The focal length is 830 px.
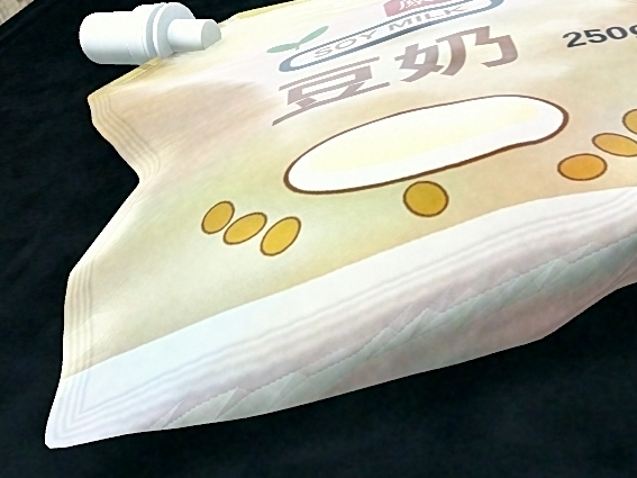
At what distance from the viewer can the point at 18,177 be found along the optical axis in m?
0.23

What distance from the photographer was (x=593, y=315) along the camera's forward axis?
13.0 cm

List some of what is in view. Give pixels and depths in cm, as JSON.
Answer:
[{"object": "pale yellow spout pouch", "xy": [413, 182], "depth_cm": 12.5}]

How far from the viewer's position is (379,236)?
12.1 centimetres

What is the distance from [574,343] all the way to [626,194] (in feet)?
0.08

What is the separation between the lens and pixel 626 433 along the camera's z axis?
11.0cm

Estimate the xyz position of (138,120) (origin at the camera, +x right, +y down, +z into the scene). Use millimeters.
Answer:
(-44, -29, 211)

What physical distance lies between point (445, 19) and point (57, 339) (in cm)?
10.4

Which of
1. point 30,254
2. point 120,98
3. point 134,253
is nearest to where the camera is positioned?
point 134,253

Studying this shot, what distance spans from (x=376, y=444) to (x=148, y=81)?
150 mm

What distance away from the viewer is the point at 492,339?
11.8 centimetres

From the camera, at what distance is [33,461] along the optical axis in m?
0.14

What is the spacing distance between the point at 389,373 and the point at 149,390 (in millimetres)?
34

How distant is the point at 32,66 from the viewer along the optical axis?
0.995ft

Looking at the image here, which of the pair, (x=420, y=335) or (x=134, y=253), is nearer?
(x=420, y=335)

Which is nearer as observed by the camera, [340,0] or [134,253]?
[134,253]

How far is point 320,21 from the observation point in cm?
22.2

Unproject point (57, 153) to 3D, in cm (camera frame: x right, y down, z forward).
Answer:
(-7.1, -2.3, 23.6)
